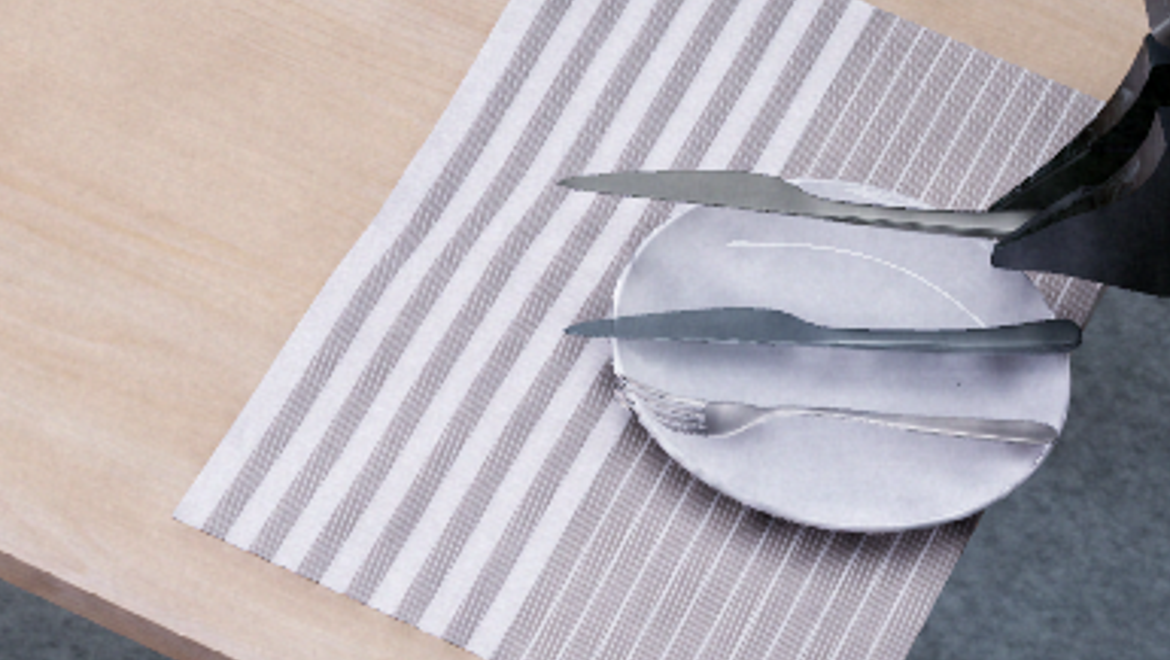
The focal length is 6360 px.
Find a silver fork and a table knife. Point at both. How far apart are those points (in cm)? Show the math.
Silver fork: at (952, 427), depth ≈ 276.1 cm
Table knife: at (977, 223), depth ≈ 279.9 cm
Difference across the image ≈ 8.7 cm
Depth difference = 279.9 - 276.1 = 3.8 cm
Straight-line distance = √(difference across the image² + depth difference²) = √(8.7² + 3.8²) = 9.5 cm
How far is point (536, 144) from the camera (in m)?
2.90
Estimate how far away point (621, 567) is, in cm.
271.9
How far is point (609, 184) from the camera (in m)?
2.81
